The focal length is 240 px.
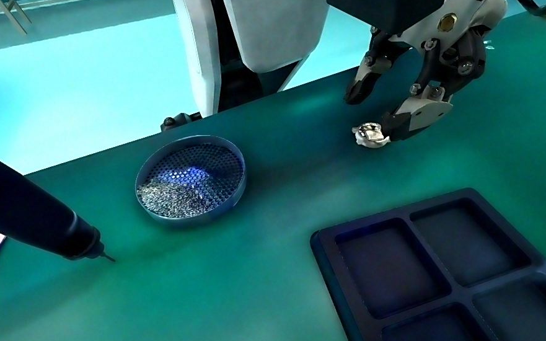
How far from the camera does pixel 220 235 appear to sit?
213 mm

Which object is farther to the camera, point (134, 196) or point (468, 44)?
point (134, 196)

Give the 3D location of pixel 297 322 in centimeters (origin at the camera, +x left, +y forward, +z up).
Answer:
(-1.7, 16.7, -10.9)

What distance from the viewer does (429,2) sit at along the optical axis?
0.406 ft

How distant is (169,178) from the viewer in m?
0.25

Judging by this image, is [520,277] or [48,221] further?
[520,277]

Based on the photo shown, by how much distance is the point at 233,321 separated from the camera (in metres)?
0.17

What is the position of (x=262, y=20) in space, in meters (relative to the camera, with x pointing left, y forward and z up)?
(0.014, 0.311, 0.193)

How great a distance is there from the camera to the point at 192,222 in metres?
0.21

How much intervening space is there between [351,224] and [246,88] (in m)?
0.59

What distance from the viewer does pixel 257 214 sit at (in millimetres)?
225

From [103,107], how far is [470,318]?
1989mm

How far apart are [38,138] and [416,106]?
195.0cm

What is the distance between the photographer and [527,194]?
0.746 feet

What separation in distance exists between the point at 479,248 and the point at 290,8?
333 mm

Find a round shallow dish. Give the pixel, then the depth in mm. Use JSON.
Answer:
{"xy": [218, 163], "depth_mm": 260}

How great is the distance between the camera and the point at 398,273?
0.601ft

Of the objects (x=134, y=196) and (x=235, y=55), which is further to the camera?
(x=235, y=55)
